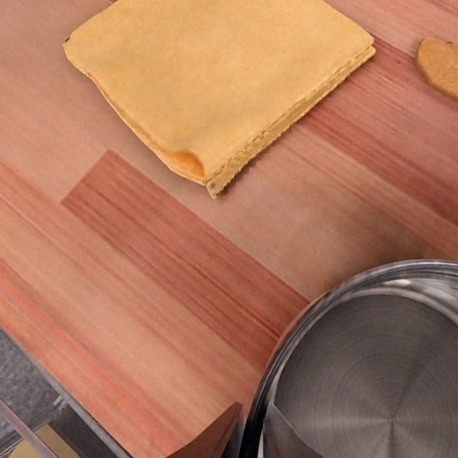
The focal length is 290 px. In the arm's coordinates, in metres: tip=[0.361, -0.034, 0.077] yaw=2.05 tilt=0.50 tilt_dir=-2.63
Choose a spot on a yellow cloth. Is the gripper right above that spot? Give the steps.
Yellow cloth: at (217, 44)
Spot straight below the gripper: (255, 385)
Offset right in the picture ≈ -0.017 m
Offset up in the picture ≈ 0.141 m
Picture right, in the arm's axes = (cos(yaw), sin(yaw)) = (cos(2.05), sin(2.05)) = (-0.461, 0.887)
Picture up, in the arm's axes = (-sin(yaw), cos(yaw)) = (-0.887, -0.461)
Move = offset right * picture right + offset up * picture up = -0.017 * (-0.461, 0.887) + 0.141 * (-0.887, -0.461) = (-0.117, -0.080) m
Target = tip + move = (0.361, -0.034) + (-0.117, -0.080) = (0.244, -0.114) m
Length of the move = sqrt((-0.117)^2 + (-0.080)^2) = 0.142 m
Lined up (within 0.02 m)? 0.142 >= 0.02, so no
